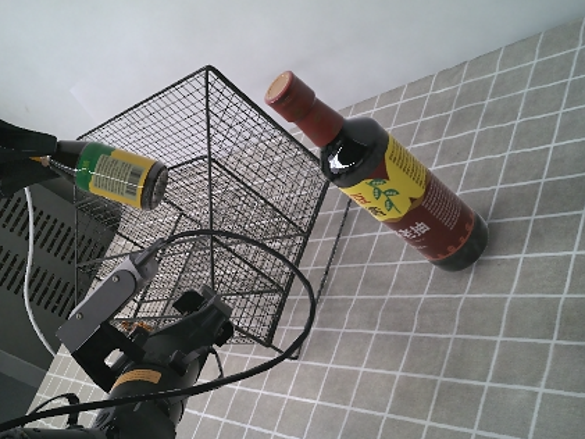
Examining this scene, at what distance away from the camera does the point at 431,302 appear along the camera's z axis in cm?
63.1

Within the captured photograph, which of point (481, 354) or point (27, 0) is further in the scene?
point (27, 0)

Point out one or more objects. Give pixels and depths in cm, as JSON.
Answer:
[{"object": "dark seasoning bottle", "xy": [428, 213], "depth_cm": 57.7}, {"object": "black wire rack", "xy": [218, 77], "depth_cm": 72.1}]

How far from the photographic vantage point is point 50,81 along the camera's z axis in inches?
45.73

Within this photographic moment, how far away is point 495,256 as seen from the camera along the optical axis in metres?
0.608

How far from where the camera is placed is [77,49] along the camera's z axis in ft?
3.445

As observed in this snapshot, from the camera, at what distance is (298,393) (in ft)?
2.302

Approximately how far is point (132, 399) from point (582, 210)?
1.296ft

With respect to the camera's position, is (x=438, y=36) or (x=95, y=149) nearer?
(x=95, y=149)

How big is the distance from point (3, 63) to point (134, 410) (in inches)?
35.09

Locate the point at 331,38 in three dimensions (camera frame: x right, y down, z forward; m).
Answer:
(0.048, -0.224, 0.844)

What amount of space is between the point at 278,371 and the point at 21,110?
32.71 inches

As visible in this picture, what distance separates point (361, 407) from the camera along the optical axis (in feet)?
2.053

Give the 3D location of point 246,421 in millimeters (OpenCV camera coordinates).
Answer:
(-50, 220, 739)

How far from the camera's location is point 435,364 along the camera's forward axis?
1.935 feet

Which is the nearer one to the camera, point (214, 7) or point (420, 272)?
point (420, 272)

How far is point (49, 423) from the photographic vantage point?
111.9cm

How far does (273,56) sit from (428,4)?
0.239 meters
